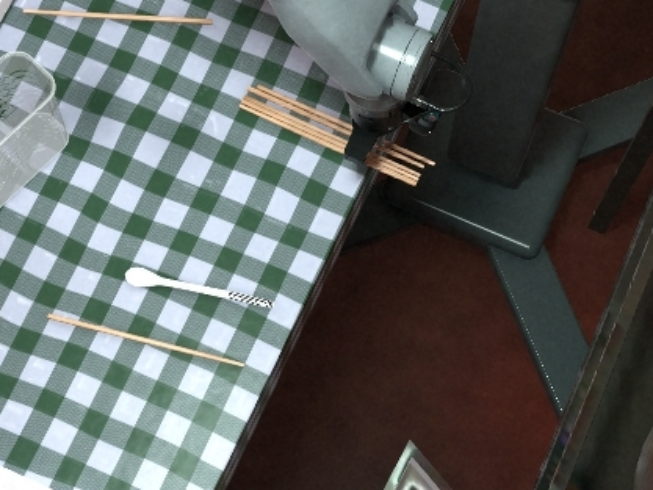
Straight-line distance, the clear container at column 13, row 169 to the white spoon at column 140, row 279: 0.20 m.
The white spoon at column 140, row 279 lies at roughly 1.79 m from the camera.
Relative to the camera, the clear container at column 13, row 169 sits at a depth of 1.77 m.
As the crow flies, the point at column 553, row 8 to the point at column 647, row 448 is 0.76 m.
Looking through the camera, the point at column 511, row 154 is about 2.29 m away.
The point at column 428, row 50 is at a depth of 1.58 m.
The estimated depth of the point at column 547, row 115 from the camera is 2.50 m.
The point at column 553, row 8 has a depth from the camera of 1.83 m.
